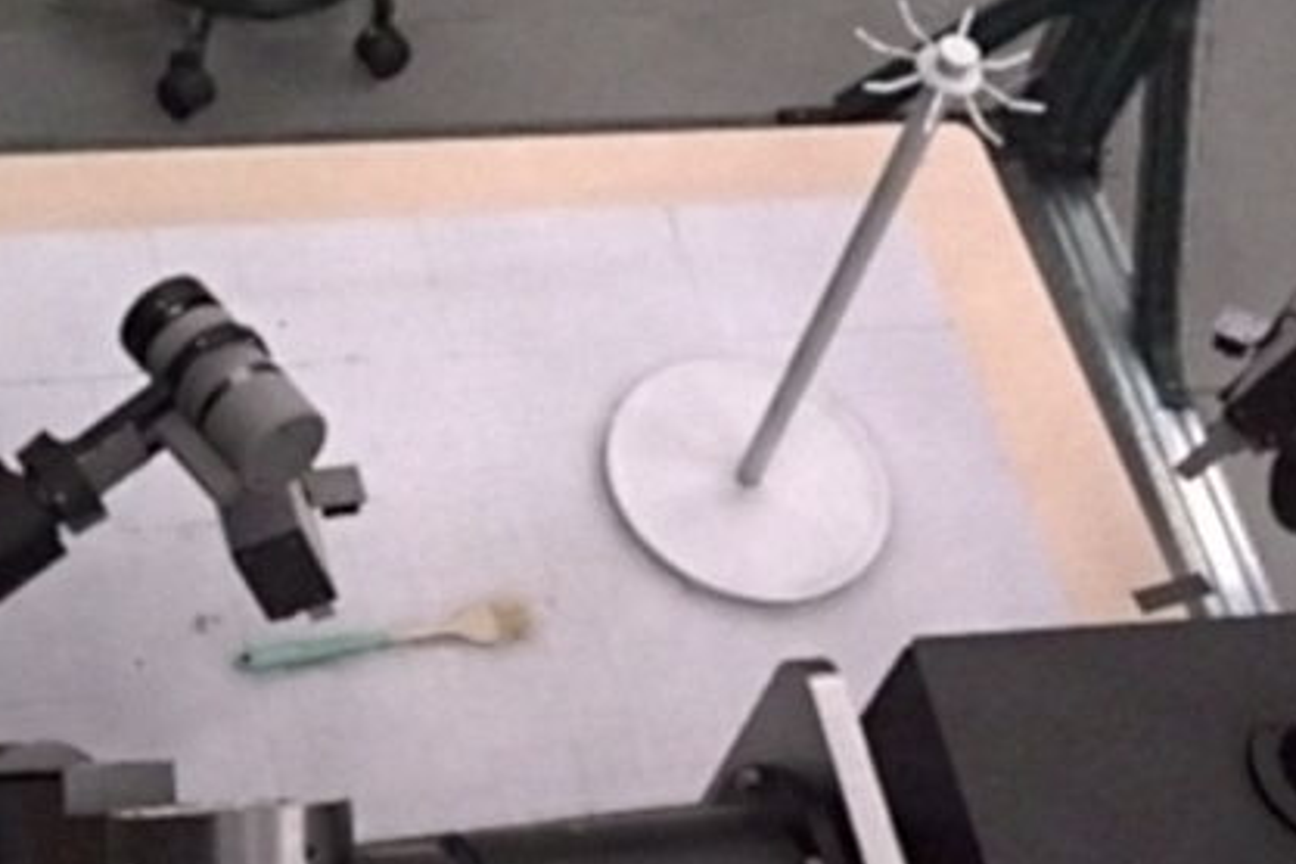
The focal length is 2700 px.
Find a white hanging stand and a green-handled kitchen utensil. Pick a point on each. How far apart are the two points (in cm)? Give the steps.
White hanging stand: pixel (707, 464), depth ≈ 188.8 cm
Green-handled kitchen utensil: pixel (473, 616), depth ≈ 177.4 cm
Difference across the image ≈ 19.1 cm
Depth difference = 188.8 − 177.4 = 11.4 cm
Distance = √(difference across the image² + depth difference²) = √(19.1² + 11.4²) = 22.2 cm
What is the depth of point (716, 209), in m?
2.045
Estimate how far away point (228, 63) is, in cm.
288.3
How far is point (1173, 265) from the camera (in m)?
2.887
